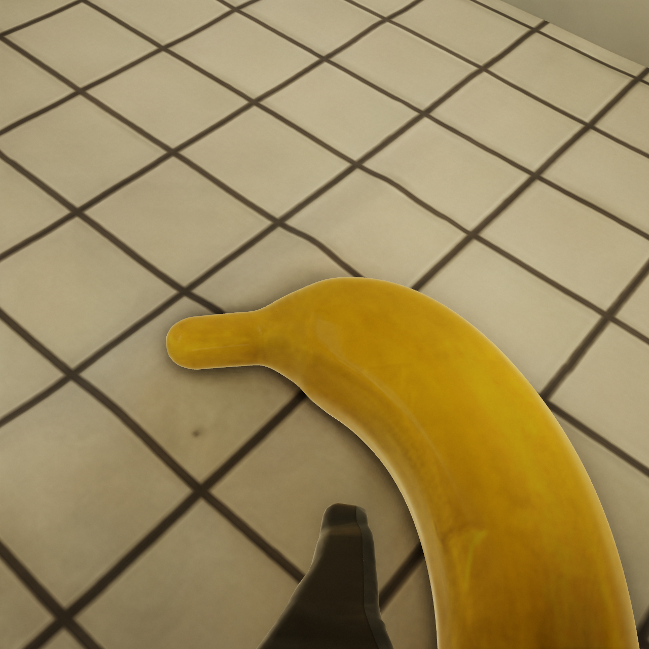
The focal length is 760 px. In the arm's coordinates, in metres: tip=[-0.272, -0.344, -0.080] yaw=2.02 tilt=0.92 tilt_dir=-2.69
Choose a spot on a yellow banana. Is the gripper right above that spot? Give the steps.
Yellow banana: pixel (565, 580)
Spot straight below the gripper: (547, 591)
Gap right in the image ≈ 0.004 m
Gap up in the image ≈ 0.001 m
Image right, in the arm's axes = (cos(yaw), sin(yaw)) = (cos(2.02), sin(2.02)) = (-0.434, 0.901)
Image up, in the arm's axes = (-sin(yaw), cos(yaw)) = (-0.901, -0.434)
Move = gap right × image right + gap up × image up = 0.004 × (-0.434, 0.901) + 0.001 × (-0.901, -0.434) = (-0.003, 0.003) m
Goal = tip + move = (-0.272, -0.344) + (-0.003, 0.003) = (-0.275, -0.341) m
Distance to move = √((-0.003)² + 0.003²) = 0.004 m
Lined up (within 0.02 m)? 0.004 < 0.02, so yes
